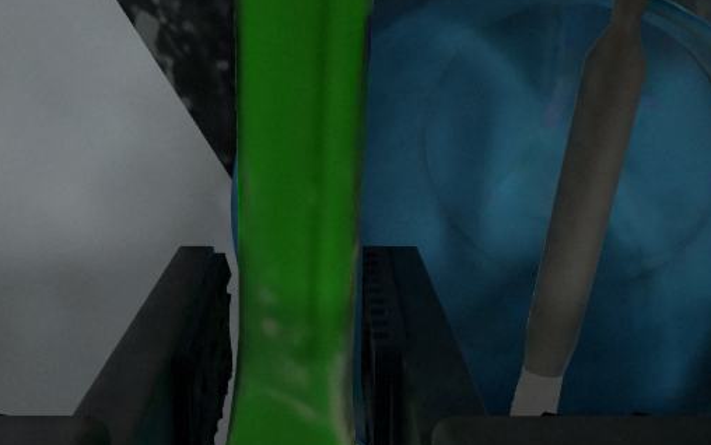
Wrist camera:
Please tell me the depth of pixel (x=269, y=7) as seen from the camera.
12.0 cm.
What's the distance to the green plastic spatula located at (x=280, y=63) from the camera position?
12.3 cm.
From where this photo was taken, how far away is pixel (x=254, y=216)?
13.6 cm.
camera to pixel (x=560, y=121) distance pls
19.8 cm.
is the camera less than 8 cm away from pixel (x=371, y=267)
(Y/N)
N.
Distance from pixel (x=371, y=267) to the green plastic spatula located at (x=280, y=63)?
3.4 cm.
